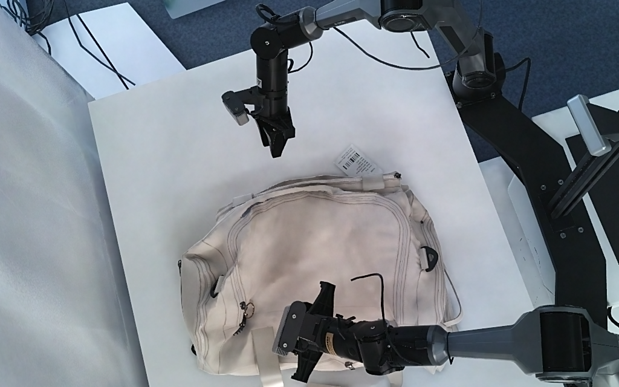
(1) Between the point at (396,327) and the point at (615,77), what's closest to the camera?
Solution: point at (396,327)
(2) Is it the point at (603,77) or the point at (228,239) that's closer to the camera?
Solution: point at (228,239)
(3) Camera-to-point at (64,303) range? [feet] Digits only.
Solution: 4.1
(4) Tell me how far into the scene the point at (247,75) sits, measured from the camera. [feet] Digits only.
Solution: 5.1
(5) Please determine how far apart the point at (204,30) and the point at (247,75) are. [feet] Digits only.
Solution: 3.2
